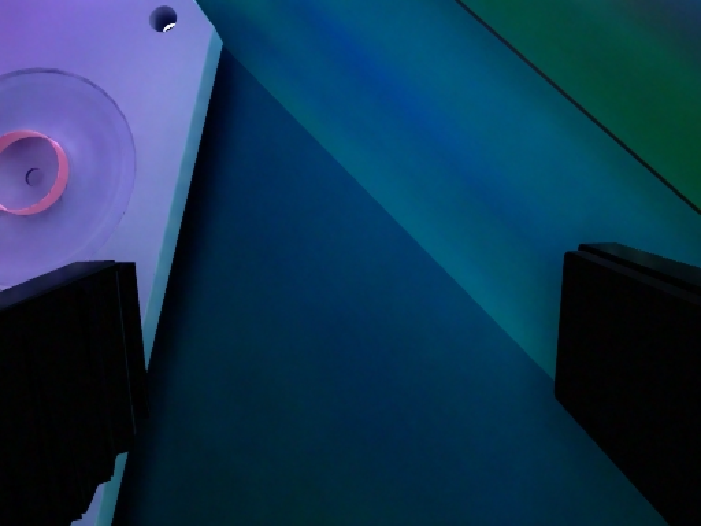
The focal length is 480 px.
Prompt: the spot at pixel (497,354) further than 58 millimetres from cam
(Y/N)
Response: Y.

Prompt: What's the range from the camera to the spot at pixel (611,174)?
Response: Around 118 millimetres.

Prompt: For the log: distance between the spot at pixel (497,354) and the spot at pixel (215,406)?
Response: Around 69 millimetres.

